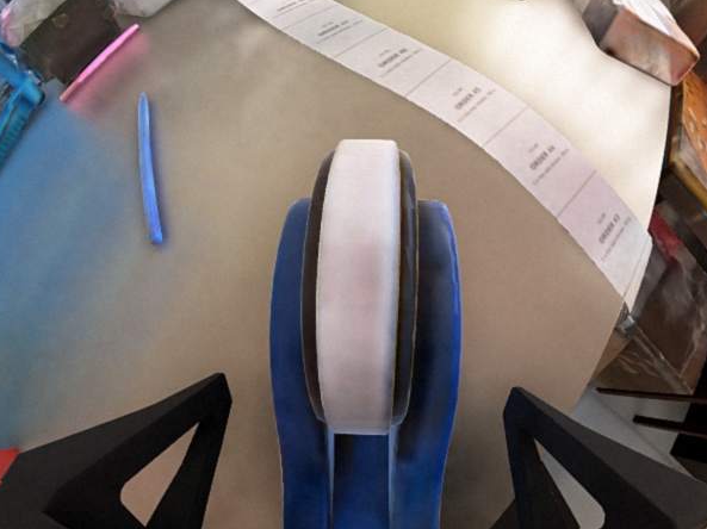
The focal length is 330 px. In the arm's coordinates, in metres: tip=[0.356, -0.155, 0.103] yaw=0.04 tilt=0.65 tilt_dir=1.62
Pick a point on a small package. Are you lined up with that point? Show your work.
Small package: at (616, 30)
Going straight down, the gripper lands at: (367, 397)
Error right in the picture: about 0.203 m
Error up in the picture: about 0.283 m
Picture right, in the arm's axes = (cos(yaw), sin(yaw)) = (cos(0.04), sin(0.04)) = (0.999, 0.040)
Picture up, in the arm's axes = (-sin(yaw), cos(yaw)) = (-0.040, 0.999)
Move = error right * picture right + error up * picture up = 0.203 * (0.999, 0.040) + 0.283 * (-0.040, 0.999) = (0.191, 0.291) m
Target = tip + move = (0.356, -0.155) + (0.191, 0.291) = (0.547, 0.136) m
Distance to move = sqrt(0.191^2 + 0.291^2) = 0.348 m
Lined up (within 0.02 m)? 0.348 >= 0.02, so no
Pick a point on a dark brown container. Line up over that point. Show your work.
Dark brown container: at (113, 31)
Going straight down, the gripper lands at: (367, 397)
Error right in the picture: about -0.294 m
Error up in the picture: about 0.324 m
Picture right, in the arm's axes = (cos(yaw), sin(yaw)) = (cos(0.04), sin(0.04)) = (0.999, 0.040)
Picture up, in the arm's axes = (-sin(yaw), cos(yaw)) = (-0.040, 0.999)
Move = error right * picture right + error up * picture up = -0.294 * (0.999, 0.040) + 0.324 * (-0.040, 0.999) = (-0.307, 0.312) m
Target = tip + move = (0.356, -0.155) + (-0.307, 0.312) = (0.049, 0.157) m
Distance to move = sqrt((-0.307)^2 + 0.312^2) = 0.438 m
Lined up before moving (within 0.02 m)? 0.438 >= 0.02, so no
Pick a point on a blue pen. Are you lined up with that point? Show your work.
Blue pen: at (146, 149)
Going straight down, the gripper lands at: (367, 397)
Error right in the picture: about -0.152 m
Error up in the picture: about 0.132 m
Picture right, in the arm's axes = (cos(yaw), sin(yaw)) = (cos(0.04), sin(0.04)) = (0.999, 0.040)
Picture up, in the arm's axes = (-sin(yaw), cos(yaw)) = (-0.040, 0.999)
Move = error right * picture right + error up * picture up = -0.152 * (0.999, 0.040) + 0.132 * (-0.040, 0.999) = (-0.157, 0.126) m
Target = tip + move = (0.356, -0.155) + (-0.157, 0.126) = (0.199, -0.029) m
Distance to move = sqrt((-0.157)^2 + 0.126^2) = 0.201 m
Lined up (within 0.02 m)? 0.201 >= 0.02, so no
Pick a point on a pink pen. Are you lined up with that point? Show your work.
Pink pen: at (72, 88)
Going straight down, the gripper lands at: (367, 397)
Error right in the picture: about -0.311 m
Error up in the picture: about 0.242 m
Picture right, in the arm's axes = (cos(yaw), sin(yaw)) = (cos(0.04), sin(0.04)) = (0.999, 0.040)
Picture up, in the arm's axes = (-sin(yaw), cos(yaw)) = (-0.040, 0.999)
Move = error right * picture right + error up * picture up = -0.311 * (0.999, 0.040) + 0.242 * (-0.040, 0.999) = (-0.320, 0.229) m
Target = tip + move = (0.356, -0.155) + (-0.320, 0.229) = (0.036, 0.074) m
Distance to move = sqrt((-0.320)^2 + 0.229^2) = 0.393 m
Lined up (within 0.02 m)? 0.393 >= 0.02, so no
